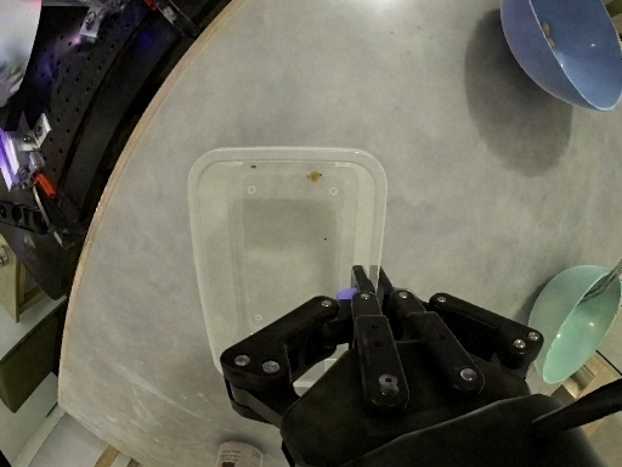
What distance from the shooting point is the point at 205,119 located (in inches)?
7.58

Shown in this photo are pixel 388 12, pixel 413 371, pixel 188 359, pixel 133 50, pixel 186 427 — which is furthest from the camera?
pixel 186 427

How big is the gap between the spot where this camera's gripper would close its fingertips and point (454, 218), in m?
0.112

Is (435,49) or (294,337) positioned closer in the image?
(294,337)

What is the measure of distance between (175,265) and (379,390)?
0.219m

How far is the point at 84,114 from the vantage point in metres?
0.192

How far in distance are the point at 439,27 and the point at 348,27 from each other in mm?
81

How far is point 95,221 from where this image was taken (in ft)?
0.708

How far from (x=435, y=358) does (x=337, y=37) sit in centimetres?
21.7

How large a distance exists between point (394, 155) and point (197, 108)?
0.527 ft

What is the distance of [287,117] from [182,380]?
30.9 cm

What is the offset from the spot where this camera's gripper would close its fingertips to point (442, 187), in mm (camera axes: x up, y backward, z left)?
(66, -41, -77)

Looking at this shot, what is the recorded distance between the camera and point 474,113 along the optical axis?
0.621ft

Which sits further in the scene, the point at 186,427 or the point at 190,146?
the point at 186,427

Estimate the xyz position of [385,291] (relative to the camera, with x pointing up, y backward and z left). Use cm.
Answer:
(-2.9, -13.0, -3.7)

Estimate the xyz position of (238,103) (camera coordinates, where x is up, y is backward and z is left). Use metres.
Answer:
(0.100, -0.190, 0.056)

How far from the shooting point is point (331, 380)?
0.245 feet

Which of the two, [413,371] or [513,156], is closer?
[413,371]

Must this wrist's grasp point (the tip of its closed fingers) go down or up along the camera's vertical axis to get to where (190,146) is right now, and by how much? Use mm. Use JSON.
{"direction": "up", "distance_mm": 98}

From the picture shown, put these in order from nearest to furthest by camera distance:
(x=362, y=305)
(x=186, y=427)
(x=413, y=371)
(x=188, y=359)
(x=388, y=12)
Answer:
(x=413, y=371) → (x=362, y=305) → (x=388, y=12) → (x=188, y=359) → (x=186, y=427)

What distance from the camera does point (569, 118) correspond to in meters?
0.183

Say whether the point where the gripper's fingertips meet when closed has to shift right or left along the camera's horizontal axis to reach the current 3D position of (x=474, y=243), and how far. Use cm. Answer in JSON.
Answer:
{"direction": "right", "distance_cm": 11.8}

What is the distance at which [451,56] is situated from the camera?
175 millimetres

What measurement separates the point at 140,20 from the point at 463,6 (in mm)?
299

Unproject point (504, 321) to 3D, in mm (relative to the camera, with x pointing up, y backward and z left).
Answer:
(-38, -92, -83)

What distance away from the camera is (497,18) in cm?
15.9

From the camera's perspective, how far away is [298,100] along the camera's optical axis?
0.189 m
